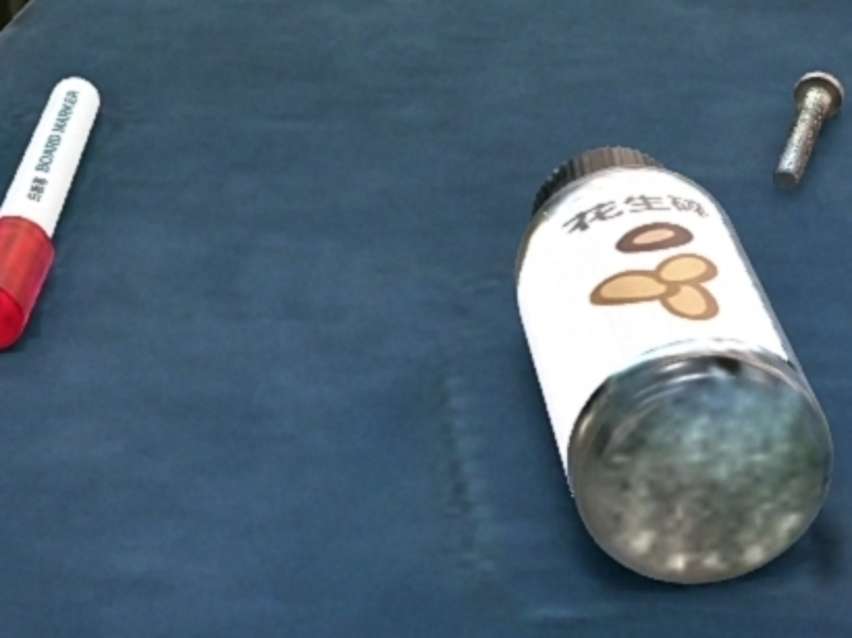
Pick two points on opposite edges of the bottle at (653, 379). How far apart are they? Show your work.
True size ≈ 5.5 cm
Endpoints: (553, 426), (778, 321)
Size in pixels = √((778 - 553)² + (426 - 321)²) = 248 px
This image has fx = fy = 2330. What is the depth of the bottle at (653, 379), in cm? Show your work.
Depth = focal length × true size / size in pixels = 2330 × 5.5 / 248 = 51.7 cm
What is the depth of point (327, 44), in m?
0.781
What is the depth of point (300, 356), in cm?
60.2
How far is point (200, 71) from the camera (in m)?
0.768
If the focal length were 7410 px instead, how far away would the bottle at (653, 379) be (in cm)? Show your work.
Depth = focal length × true size / size in pixels = 7410 × 5.5 / 248 = 164.3 cm
